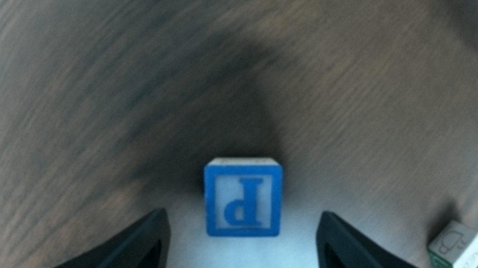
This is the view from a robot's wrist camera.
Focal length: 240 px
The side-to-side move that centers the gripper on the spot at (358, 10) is 7 centimeters right.
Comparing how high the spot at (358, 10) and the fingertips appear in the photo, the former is higher.
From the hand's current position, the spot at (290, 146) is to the right.
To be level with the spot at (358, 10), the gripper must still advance 8 centimeters.
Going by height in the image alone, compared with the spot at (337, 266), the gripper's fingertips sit higher.
